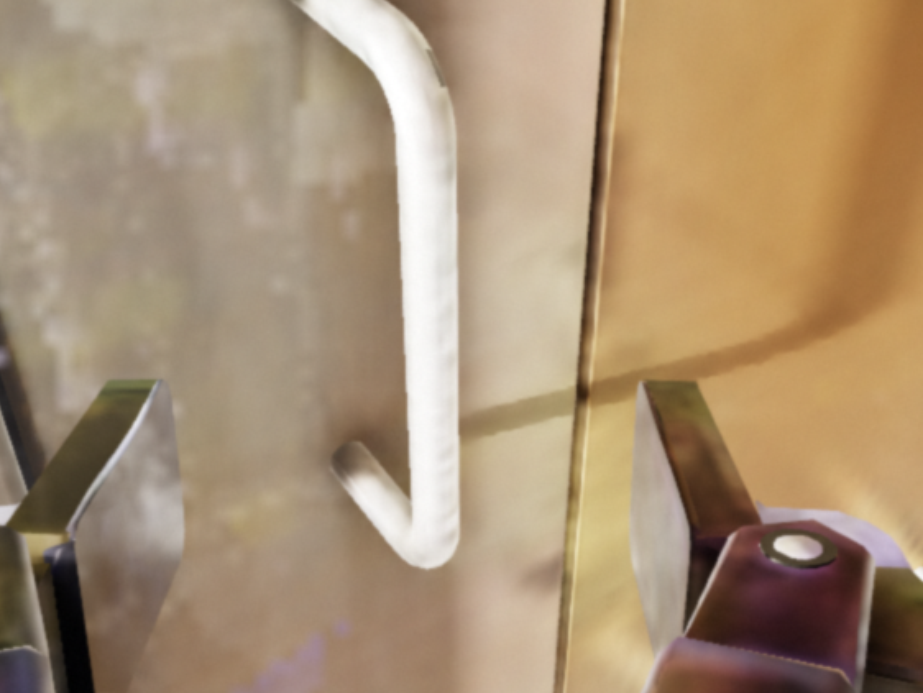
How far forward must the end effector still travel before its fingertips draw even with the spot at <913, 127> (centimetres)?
Something like 15.2 cm.

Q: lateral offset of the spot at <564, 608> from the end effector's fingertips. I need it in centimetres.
Around 3.1 cm right.

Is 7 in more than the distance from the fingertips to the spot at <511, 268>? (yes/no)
Yes.

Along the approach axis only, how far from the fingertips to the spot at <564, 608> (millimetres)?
The spot at <564, 608>: 149 mm.

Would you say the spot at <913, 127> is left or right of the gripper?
Easy: right.

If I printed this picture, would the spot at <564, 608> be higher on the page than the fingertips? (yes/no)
No.

